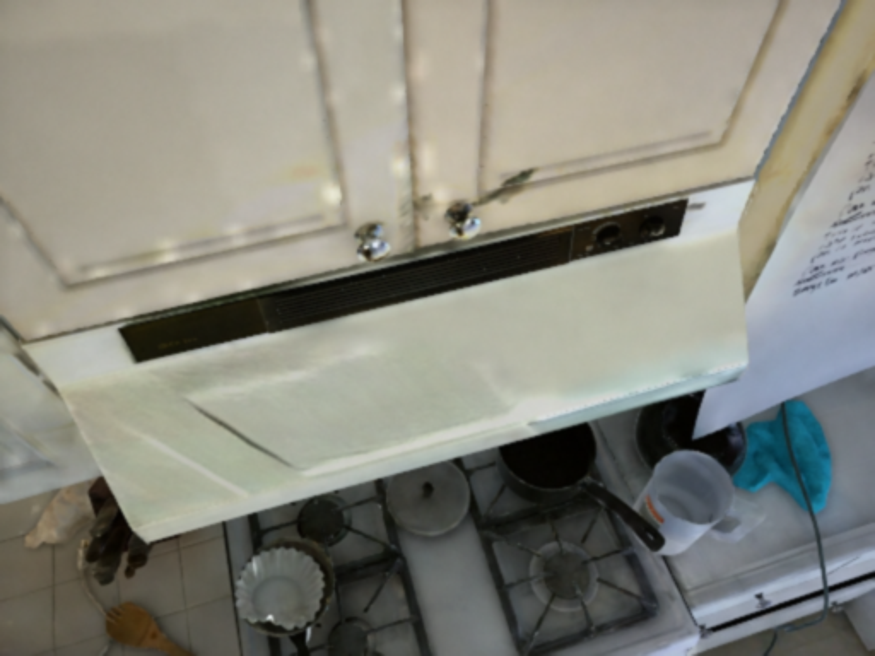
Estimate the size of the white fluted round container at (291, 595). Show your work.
Actual size ~ 14.2 cm
Edges: (239, 579), (322, 595)
Size in pixels = sqrt((322 - 239)**2 + (595 - 579)**2) = 85 px
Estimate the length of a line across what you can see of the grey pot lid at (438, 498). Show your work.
Actual size ~ 15.6 cm
Edges: (389, 512), (469, 490)
Size in pixels = sqrt((469 - 389)**2 + (512 - 490)**2) = 83 px
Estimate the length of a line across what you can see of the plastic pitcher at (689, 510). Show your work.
Actual size ~ 15.5 cm
Edges: (653, 474), (718, 539)
Size in pixels = sqrt((718 - 653)**2 + (539 - 474)**2) = 92 px
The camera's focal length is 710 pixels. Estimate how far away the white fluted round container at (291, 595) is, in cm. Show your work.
Depth = focal length * actual size / size in pixels = 710 * 14.2 / 85 = 118.6 cm
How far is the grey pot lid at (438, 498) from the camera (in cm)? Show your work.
Depth = focal length * actual size / size in pixels = 710 * 15.6 / 83 = 133.4 cm
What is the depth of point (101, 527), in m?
1.040
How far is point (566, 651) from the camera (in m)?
1.210
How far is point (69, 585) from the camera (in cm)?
127.4
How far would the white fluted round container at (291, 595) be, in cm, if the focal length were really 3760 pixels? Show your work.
Depth = focal length * actual size / size in pixels = 3760 * 14.2 / 85 = 628.1 cm
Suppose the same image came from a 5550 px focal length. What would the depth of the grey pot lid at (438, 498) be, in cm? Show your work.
Depth = focal length * actual size / size in pixels = 5550 * 15.6 / 83 = 1043.1 cm
